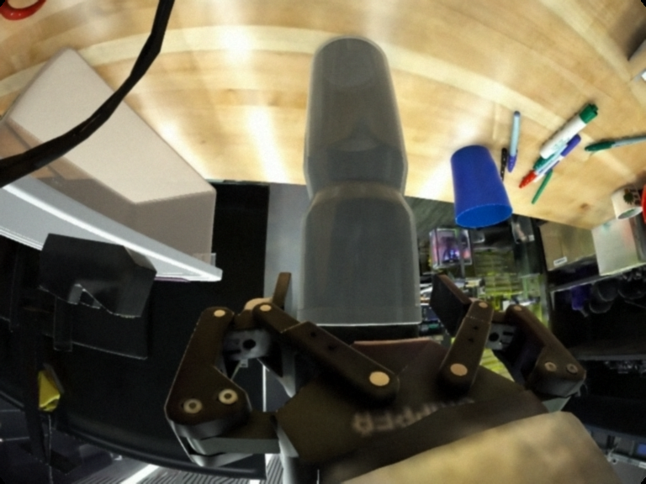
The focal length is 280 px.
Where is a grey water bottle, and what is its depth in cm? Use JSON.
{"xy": [341, 281], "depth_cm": 12.8}
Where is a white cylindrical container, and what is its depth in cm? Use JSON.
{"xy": [632, 200], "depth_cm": 31.2}
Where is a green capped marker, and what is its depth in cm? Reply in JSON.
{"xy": [545, 151], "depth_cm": 28.4}
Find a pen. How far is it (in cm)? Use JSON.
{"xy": [515, 123], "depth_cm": 25.6}
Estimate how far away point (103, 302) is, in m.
0.203
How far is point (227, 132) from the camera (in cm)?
31.5
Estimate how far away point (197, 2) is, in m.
0.144
